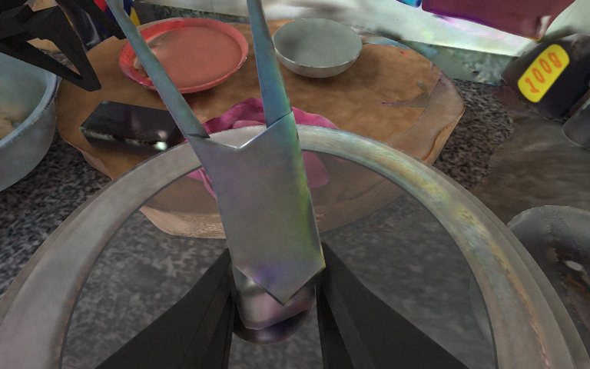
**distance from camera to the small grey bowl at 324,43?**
0.513 metres

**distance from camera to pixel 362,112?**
0.429 metres

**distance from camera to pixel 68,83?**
0.451 metres

